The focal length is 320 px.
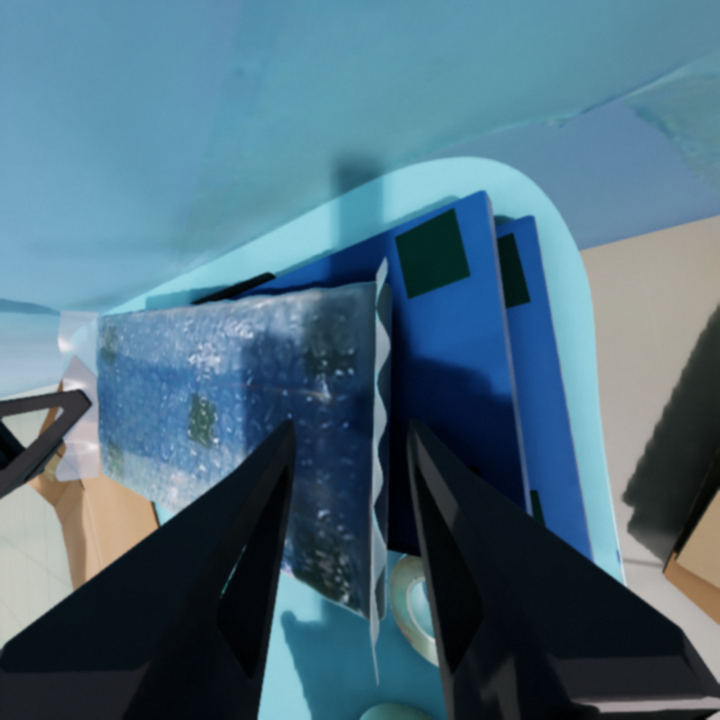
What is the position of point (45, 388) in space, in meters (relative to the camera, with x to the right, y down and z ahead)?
(-1.410, 0.129, 1.437)

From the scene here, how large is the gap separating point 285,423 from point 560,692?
0.276 ft

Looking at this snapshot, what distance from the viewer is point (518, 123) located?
0.144 metres

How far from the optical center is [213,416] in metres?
0.163

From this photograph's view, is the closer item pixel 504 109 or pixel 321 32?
pixel 321 32

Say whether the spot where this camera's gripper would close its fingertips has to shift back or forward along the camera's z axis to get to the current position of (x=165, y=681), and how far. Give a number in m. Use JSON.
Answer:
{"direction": "back", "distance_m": 0.073}

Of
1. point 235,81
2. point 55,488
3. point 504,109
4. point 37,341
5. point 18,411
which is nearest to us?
point 235,81

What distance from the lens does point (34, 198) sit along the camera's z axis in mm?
161

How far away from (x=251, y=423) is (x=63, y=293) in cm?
28.6

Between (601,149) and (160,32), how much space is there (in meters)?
0.199

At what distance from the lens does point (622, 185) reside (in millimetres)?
206

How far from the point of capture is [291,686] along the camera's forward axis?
198 mm

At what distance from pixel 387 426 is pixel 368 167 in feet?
0.431

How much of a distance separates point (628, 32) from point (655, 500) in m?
0.354

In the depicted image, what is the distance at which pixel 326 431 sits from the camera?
123 millimetres

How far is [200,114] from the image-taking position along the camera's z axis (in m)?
0.123

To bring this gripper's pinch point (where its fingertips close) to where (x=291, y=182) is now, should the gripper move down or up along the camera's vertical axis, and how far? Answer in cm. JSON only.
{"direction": "up", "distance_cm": 11.9}

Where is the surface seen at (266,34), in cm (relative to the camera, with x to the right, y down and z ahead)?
(-2.8, -9.9, 9.7)

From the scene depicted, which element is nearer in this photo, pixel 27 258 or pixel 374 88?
pixel 374 88

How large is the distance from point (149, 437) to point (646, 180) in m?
0.354

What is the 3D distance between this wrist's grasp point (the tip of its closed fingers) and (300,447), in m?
0.029

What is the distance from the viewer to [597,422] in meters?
0.111

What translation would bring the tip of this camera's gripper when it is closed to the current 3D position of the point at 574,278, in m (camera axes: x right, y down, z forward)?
(0.080, -0.055, 0.002)

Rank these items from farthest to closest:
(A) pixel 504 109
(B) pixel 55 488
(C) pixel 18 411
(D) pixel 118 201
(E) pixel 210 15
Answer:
1. (B) pixel 55 488
2. (C) pixel 18 411
3. (D) pixel 118 201
4. (A) pixel 504 109
5. (E) pixel 210 15

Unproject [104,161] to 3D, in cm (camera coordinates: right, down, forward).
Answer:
(-11.3, -8.8, 14.1)

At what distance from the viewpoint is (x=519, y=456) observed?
9.8 cm

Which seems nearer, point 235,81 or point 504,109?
point 235,81
